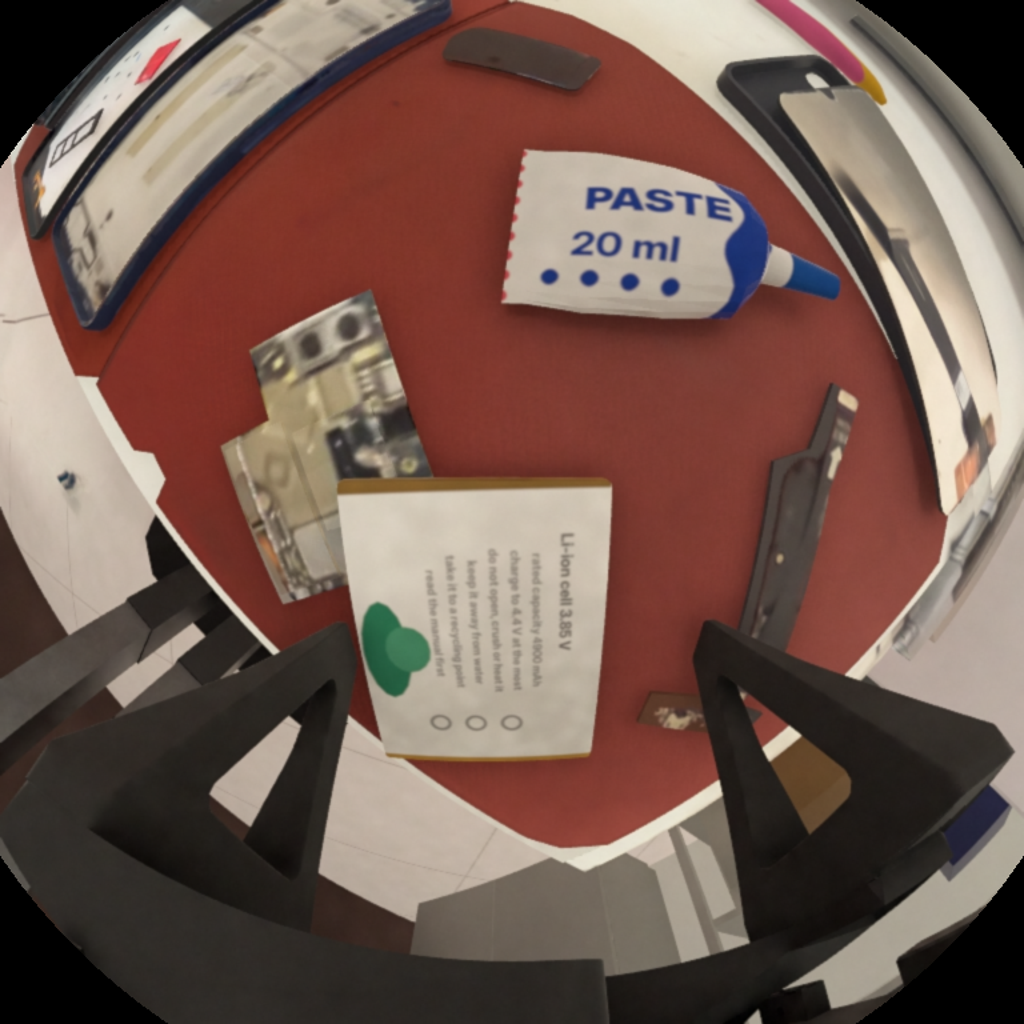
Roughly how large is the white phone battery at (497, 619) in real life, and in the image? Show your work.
Physical size ≈ 6.3 cm
Edges: (354, 619), (604, 619)
Apparent size = 604 - 354 = 250 px
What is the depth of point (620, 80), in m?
0.075
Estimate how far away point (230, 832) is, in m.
0.042
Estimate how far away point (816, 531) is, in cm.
10.1
